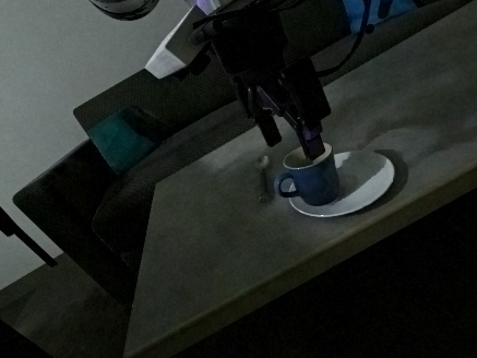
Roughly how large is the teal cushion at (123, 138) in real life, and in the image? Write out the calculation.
Physical size ≈ 24.5 cm
Edge pixels: (102, 154), (148, 122)
Size in pixels = √((148 - 102)² + (154 - 122)²) = 56 px
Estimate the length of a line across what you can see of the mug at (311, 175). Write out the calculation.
Physical size ≈ 8.0 cm
Edge pixels: (275, 181), (338, 172)
Size in pixels = √((338 - 275)² + (181 - 172)²) = 64 px
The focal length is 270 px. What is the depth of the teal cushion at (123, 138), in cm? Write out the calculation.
Depth = focal length · physical size / size in pixels = 270 · 24.5 / 56 = 118.1 cm
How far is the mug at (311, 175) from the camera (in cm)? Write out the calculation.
Depth = focal length · physical size / size in pixels = 270 · 8.0 / 64 = 33.8 cm
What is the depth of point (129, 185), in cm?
97.0
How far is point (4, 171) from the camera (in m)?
1.500
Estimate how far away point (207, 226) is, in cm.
47.8
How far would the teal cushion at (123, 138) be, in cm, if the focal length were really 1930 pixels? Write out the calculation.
Depth = focal length · physical size / size in pixels = 1930 · 24.5 / 56 = 844.4 cm
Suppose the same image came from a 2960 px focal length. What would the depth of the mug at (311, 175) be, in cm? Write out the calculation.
Depth = focal length · physical size / size in pixels = 2960 · 8.0 / 64 = 370.0 cm
